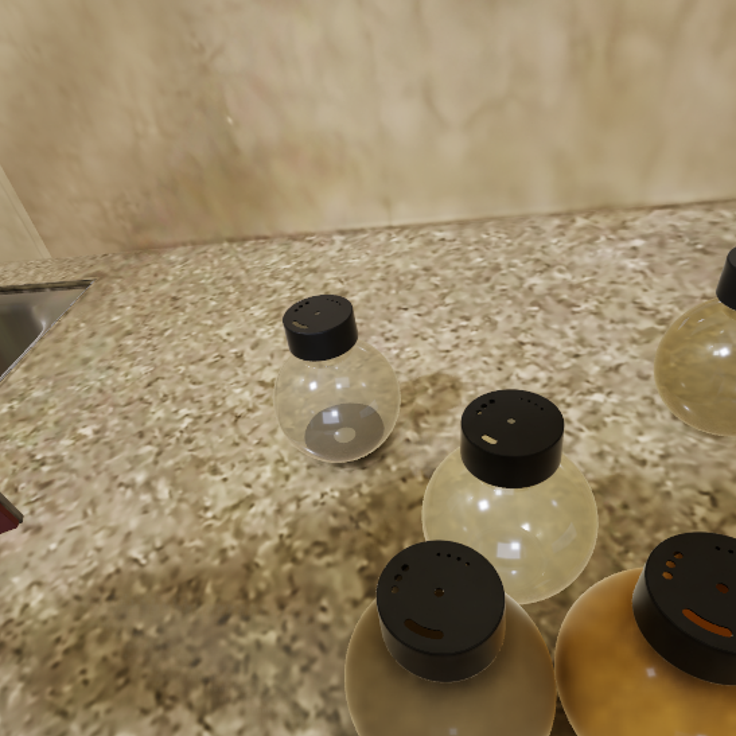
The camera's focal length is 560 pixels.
depth margin the surface at column 374, row 244 over the surface at column 533, row 289 - 4.5 in.
depth margin the surface at column 304, row 213 over the surface at column 452, row 8 - 5.0 in.
depth margin the surface at column 476, row 462 over the surface at column 499, row 659 - 1.8 in.
viewer distance to the surface at column 242, row 190 - 24.8 in.
Euclidean the surface at column 476, row 462–the surface at column 304, row 213 - 18.7 in.
